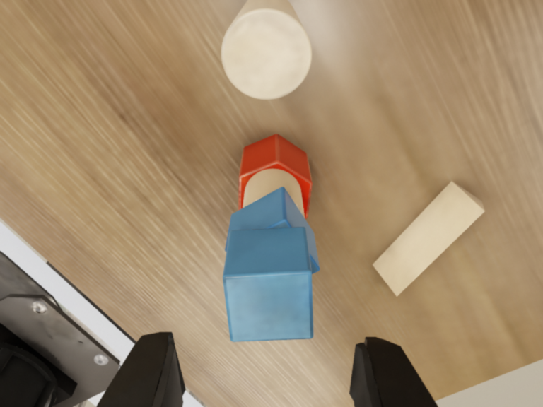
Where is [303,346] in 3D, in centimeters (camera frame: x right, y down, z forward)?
(2.4, 10.9, 33.6)

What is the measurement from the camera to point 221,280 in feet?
1.00

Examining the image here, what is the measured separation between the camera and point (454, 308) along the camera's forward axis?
12.54 inches

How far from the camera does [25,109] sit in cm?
24.5

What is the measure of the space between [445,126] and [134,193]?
0.618ft

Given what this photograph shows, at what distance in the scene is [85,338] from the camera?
1.113 feet

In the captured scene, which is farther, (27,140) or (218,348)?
(218,348)

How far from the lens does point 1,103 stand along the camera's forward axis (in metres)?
0.24

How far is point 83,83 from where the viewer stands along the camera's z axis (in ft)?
0.78

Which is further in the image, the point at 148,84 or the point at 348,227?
the point at 348,227

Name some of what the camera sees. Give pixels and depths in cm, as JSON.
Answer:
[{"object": "tall wooden cylinder", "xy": [249, 60], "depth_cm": 14.6}, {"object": "red hexagonal block", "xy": [264, 152], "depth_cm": 23.5}, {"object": "wooden triangular prism", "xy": [454, 202], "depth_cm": 26.5}, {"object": "blue cube", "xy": [270, 284], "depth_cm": 14.5}]

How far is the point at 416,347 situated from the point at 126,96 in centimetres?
27.2

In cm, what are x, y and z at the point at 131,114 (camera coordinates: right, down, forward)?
(-7.8, -5.0, 24.7)

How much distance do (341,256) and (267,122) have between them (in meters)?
0.10

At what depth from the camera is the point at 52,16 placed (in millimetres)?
222

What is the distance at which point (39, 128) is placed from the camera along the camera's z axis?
25.1 centimetres

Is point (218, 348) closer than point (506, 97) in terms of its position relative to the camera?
No

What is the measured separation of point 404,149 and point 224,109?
10.7 cm
